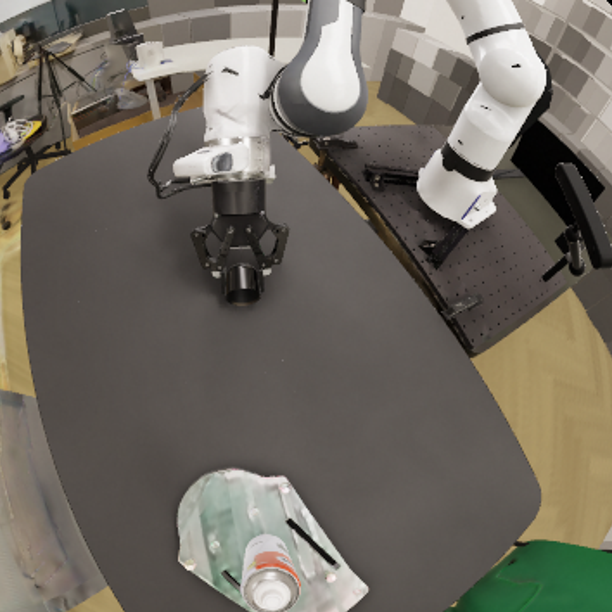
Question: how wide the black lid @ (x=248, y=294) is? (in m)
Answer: 0.048 m

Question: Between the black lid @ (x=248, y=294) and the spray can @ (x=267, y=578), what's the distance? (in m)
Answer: 0.396 m

